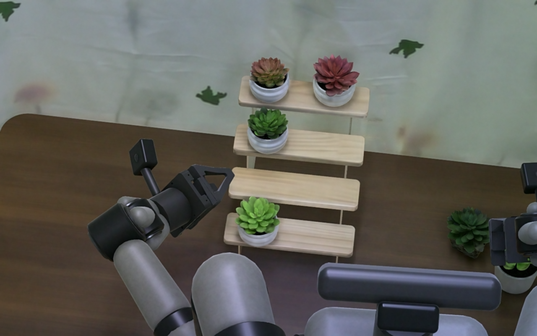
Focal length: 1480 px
How wide must the gripper open to fit around the light green succulent @ <252, 232> (centimeters)? Round it. Number only.
7

For a 3cm opening, is the pink red succulent @ <332, 82> narrow enough? Answer yes or no.
no

Determine the distance from the dark green succulent @ <462, 239> to the orange brown succulent @ <266, 90>. [centimeters] Round it. Number only.
38

width check, the orange brown succulent @ <266, 90> vs 7.8cm: is it wider
Answer yes or no.
no

